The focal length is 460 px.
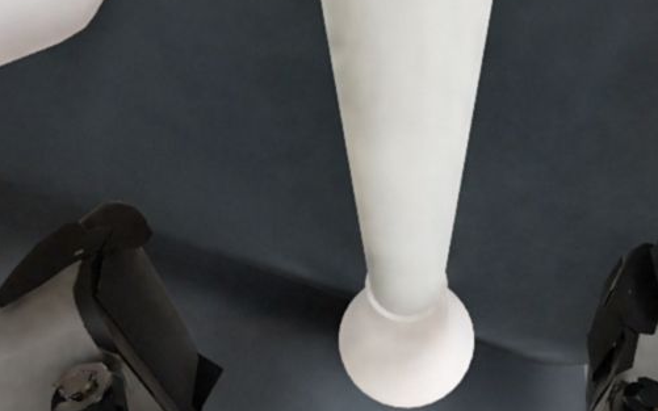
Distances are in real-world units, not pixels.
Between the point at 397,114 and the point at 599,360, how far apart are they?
70 mm

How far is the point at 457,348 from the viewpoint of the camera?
0.19 metres

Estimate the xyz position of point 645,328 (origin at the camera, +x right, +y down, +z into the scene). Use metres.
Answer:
(0.066, 0.025, 0.083)

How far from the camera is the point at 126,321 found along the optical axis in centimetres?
9.4

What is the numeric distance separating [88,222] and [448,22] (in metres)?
0.08

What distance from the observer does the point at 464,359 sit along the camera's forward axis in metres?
0.20

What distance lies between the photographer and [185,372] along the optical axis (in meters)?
0.12

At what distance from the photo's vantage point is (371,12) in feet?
0.21

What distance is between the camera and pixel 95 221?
100 millimetres

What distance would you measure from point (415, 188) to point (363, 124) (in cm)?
1.9

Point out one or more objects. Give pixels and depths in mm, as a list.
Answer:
- white leg segment (401, 68): 70 mm

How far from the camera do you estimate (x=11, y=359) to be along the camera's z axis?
0.08m

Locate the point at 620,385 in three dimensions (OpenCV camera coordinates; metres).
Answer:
(0.054, 0.033, 0.073)

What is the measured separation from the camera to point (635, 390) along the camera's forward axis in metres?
0.07
